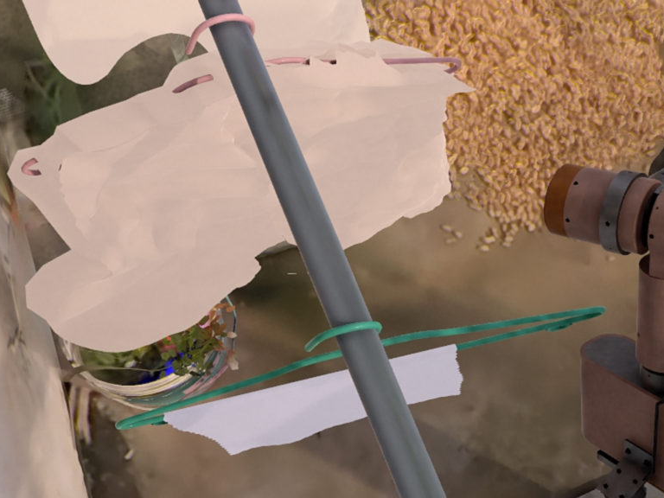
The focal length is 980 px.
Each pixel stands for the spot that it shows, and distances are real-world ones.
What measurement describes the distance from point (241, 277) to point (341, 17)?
372 mm

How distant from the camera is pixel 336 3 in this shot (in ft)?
4.183

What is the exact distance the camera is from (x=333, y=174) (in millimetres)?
1149

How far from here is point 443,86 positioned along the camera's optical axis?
99.4cm

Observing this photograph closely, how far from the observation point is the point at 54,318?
111.9cm

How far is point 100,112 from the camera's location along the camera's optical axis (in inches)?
35.71

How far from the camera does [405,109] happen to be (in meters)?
1.068

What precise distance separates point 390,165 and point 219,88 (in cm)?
32.2

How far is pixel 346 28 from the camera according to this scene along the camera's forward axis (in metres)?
1.369

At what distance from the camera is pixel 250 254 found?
1.246 metres

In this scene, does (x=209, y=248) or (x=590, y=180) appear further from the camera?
(x=209, y=248)

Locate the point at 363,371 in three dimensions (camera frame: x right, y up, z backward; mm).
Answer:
(23, -88, -707)

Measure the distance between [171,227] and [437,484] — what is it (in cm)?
51.7

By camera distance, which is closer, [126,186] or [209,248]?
[126,186]

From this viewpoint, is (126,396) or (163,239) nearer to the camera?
(163,239)

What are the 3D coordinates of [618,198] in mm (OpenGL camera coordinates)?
(196, 35, -669)

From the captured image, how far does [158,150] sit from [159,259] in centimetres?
25.5
